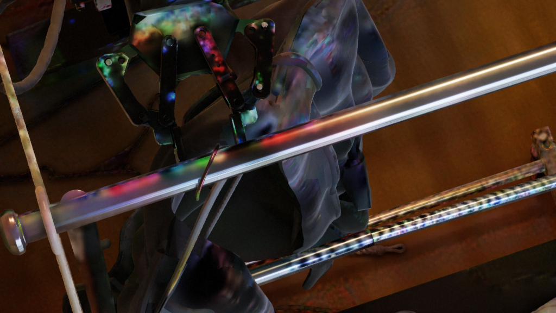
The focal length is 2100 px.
1. distance camera the spot at [210, 276]
Give it in feet.
5.5 ft
2. distance camera the spot at [75, 178]
Give it in feet.
10.5 ft
3. distance camera the metal clothes rack seen at [513, 65]
Give it in feet.
5.1 ft
4. distance camera the spot at [543, 60]
Give it in feet.
5.1 ft
5. distance camera the spot at [47, 290]
Give it in feet.
10.4 ft
6. distance camera the spot at [224, 164]
Give it in feet.
5.0 ft
